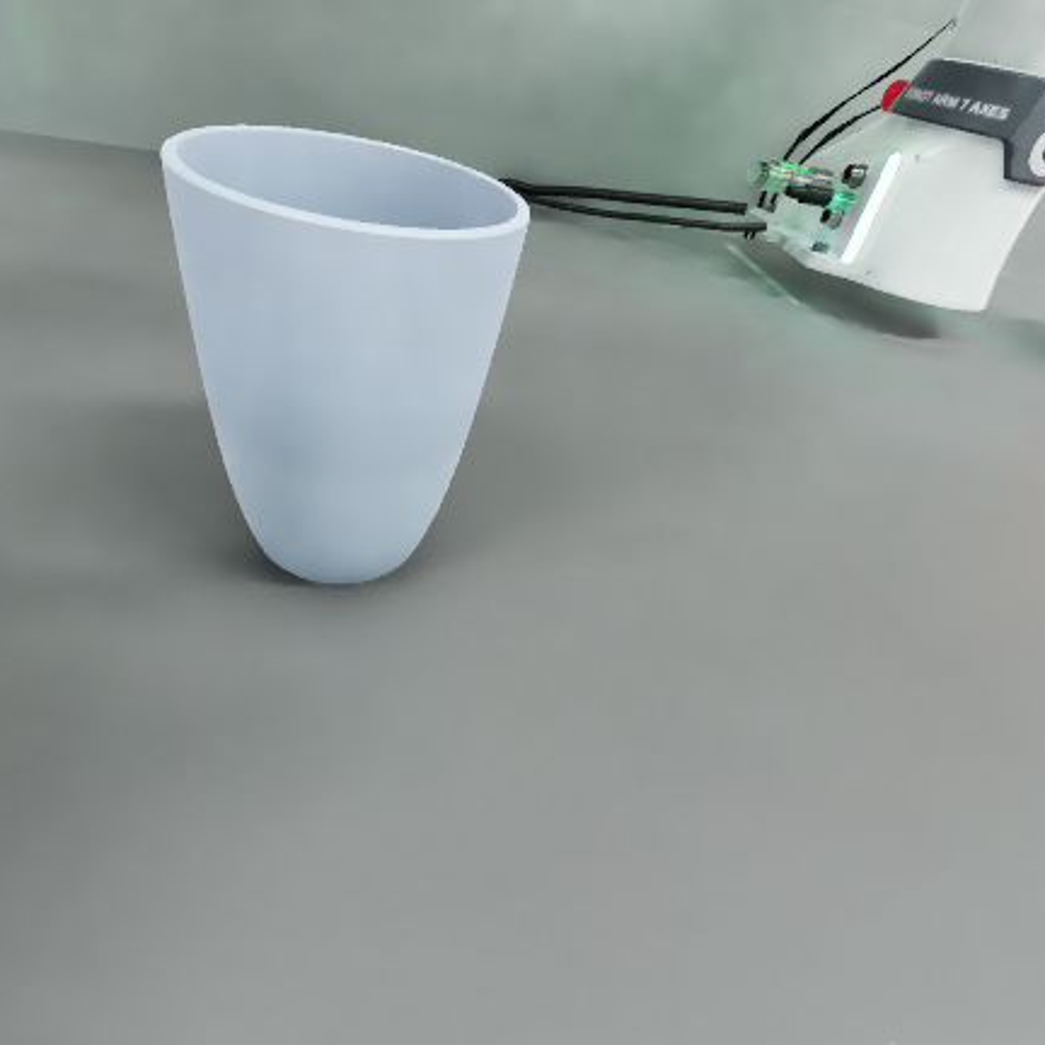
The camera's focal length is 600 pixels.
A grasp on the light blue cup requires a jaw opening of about 7 cm.
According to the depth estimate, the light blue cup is 11 cm from the camera.
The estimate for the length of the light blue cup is 11 cm.
